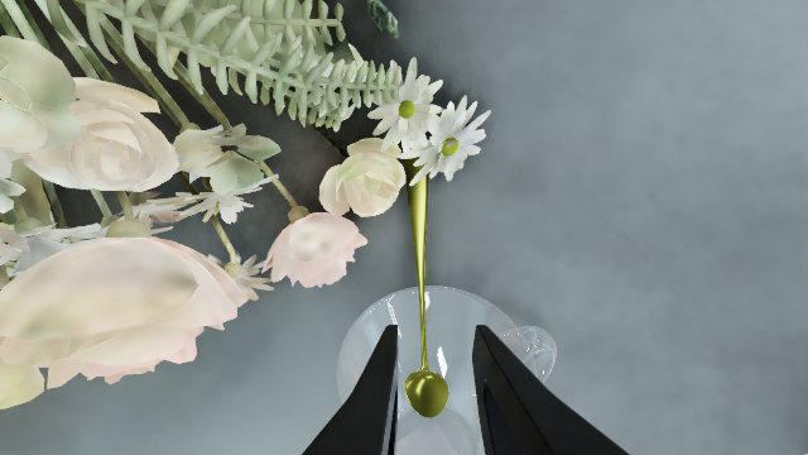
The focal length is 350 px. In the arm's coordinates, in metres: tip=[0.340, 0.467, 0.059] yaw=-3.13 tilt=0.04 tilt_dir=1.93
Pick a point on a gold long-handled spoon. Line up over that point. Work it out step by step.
Gold long-handled spoon: at (427, 403)
Where the gripper would land: (423, 231)
Offset right in the image ≈ 0.005 m
Offset up in the image ≈ -0.116 m
Image right, in the arm's axes = (cos(yaw), sin(yaw)) = (cos(-3.13), sin(-3.13)) = (-1.000, -0.012)
Image up, in the arm's axes = (-sin(yaw), cos(yaw)) = (0.012, -1.000)
Move = offset right × image right + offset up × image up = 0.005 × (-1.000, -0.012) + (-0.116) × (0.012, -1.000) = (-0.006, 0.116) m
Goal = tip + move = (0.340, 0.467) + (-0.006, 0.116) = (0.334, 0.583) m
Distance to move = √((-0.006)² + 0.116²) = 0.116 m
Lined up before moving (within 0.02 m)? 0.116 ≥ 0.02, so no
